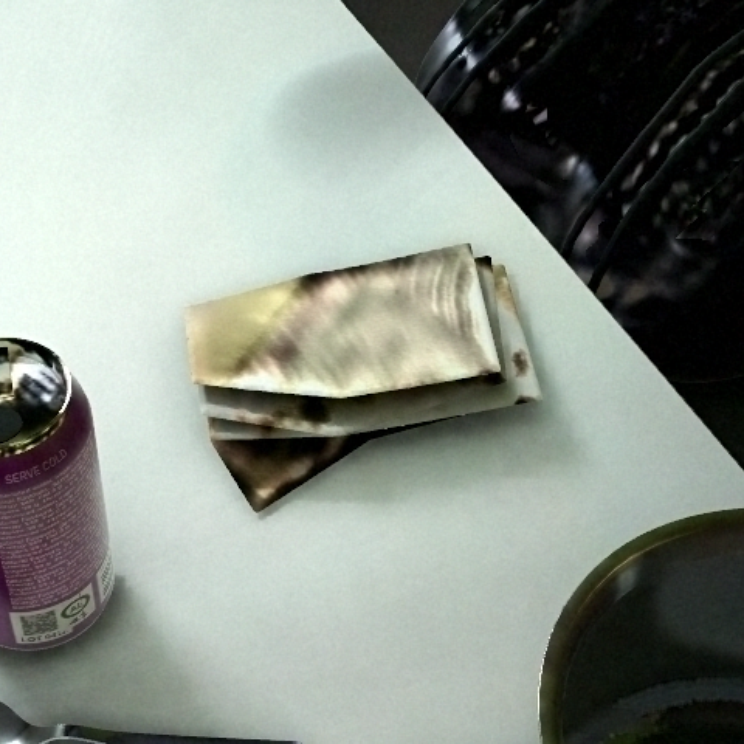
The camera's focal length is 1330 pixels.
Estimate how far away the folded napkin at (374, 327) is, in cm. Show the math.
Actual size ≈ 14.7 cm
Endpoints: (190, 364), (485, 306)
Size in pixels = sqrt((485 - 190)^2 + (364 - 306)^2) = 301 px
Distance = focal length * actual size / size in pixels = 1330 * 14.7 / 301 = 65.0 cm
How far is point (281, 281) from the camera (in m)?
0.690
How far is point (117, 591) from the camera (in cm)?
55.8
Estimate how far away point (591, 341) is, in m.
0.653
